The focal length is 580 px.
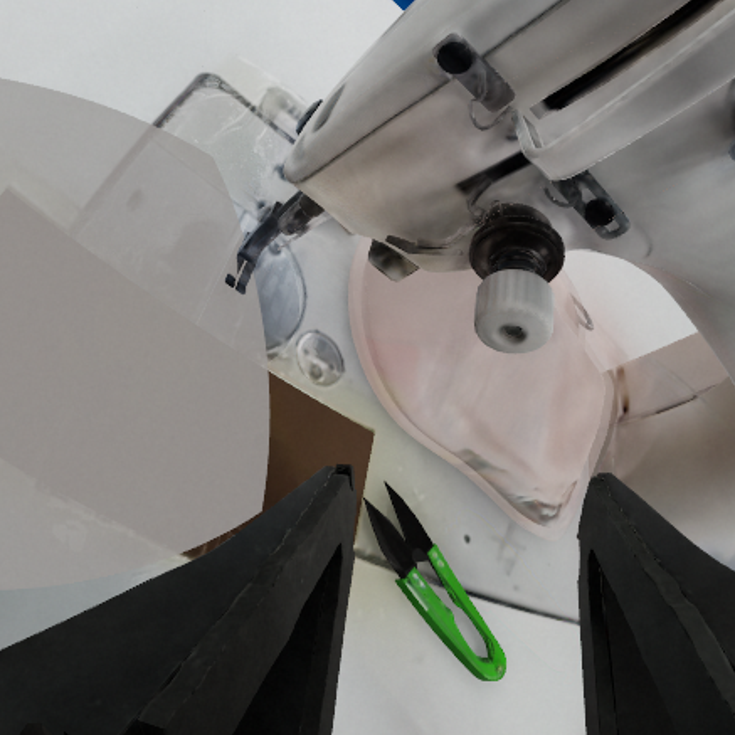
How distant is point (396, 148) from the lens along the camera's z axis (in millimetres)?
145

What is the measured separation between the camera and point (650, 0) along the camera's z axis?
8.8 cm

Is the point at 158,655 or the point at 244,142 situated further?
the point at 244,142

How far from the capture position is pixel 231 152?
257mm

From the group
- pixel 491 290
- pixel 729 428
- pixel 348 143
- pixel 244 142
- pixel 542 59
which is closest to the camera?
pixel 542 59

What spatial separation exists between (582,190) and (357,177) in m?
0.07

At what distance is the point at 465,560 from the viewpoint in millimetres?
266

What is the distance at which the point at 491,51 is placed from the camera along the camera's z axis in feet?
0.35

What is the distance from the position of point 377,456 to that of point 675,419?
0.20m

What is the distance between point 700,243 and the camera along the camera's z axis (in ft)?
0.44

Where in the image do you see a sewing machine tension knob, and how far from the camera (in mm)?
[532, 305], 123 mm

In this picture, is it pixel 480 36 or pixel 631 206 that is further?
pixel 631 206

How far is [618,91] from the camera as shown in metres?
0.11

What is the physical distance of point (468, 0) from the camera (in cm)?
10.5

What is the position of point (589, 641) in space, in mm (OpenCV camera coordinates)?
(33, 45, 81)

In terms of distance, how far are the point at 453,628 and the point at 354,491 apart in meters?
0.17

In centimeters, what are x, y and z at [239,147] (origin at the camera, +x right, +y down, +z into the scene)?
(-6.5, -10.3, 26.1)

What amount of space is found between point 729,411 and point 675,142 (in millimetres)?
241
